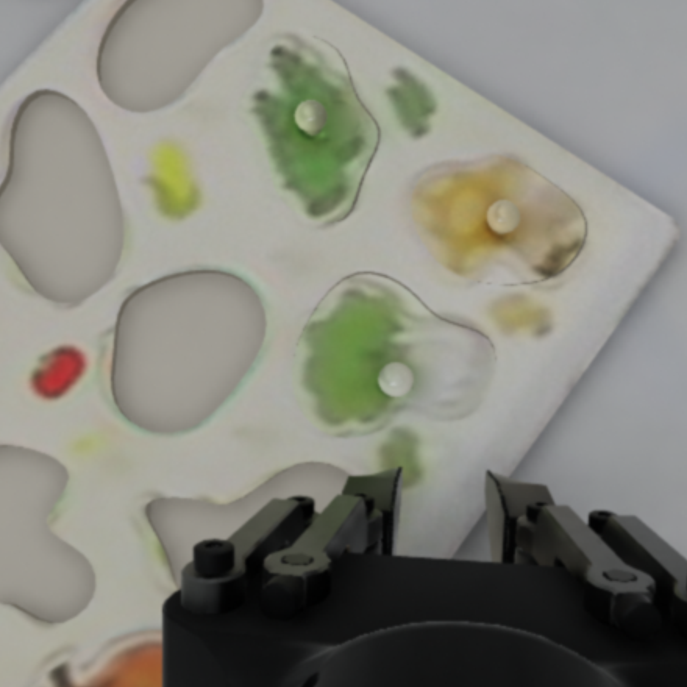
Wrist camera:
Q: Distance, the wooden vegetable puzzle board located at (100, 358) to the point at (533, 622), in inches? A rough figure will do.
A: 8 inches
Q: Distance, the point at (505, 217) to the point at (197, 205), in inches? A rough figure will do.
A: 4 inches
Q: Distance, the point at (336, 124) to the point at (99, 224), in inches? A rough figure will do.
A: 4 inches
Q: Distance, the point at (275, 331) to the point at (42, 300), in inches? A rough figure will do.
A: 3 inches
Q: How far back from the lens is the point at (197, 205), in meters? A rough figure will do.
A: 0.30 meters
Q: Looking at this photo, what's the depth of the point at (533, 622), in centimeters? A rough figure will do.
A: 12 centimeters
